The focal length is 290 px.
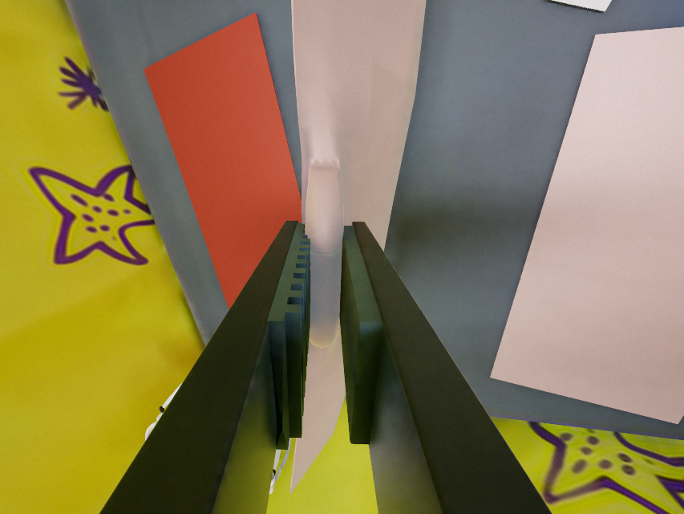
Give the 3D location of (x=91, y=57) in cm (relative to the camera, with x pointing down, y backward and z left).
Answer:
(-16.9, -23.2, 21.3)

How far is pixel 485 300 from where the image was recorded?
21.9 cm

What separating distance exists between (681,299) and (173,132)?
363mm

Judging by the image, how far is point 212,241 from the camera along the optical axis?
26.7 cm

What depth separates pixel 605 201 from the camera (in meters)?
0.18

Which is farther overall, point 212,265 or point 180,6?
point 212,265

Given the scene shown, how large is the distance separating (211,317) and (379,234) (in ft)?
0.79

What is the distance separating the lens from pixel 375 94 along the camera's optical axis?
0.10m

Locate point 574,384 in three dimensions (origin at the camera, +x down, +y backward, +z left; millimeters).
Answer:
(90, -222, -162)

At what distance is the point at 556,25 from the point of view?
0.511ft

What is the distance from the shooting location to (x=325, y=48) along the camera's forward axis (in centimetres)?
7.1

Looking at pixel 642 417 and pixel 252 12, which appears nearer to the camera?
pixel 252 12

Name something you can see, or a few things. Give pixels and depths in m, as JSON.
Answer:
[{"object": "red envelope", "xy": [236, 99], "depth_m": 0.210}]

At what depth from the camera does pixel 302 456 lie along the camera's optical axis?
0.12 metres

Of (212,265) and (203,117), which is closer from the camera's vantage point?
(203,117)

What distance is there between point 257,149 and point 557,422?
12.19 inches

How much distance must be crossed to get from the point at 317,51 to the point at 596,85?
165 millimetres

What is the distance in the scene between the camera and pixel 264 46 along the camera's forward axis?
7.56 inches
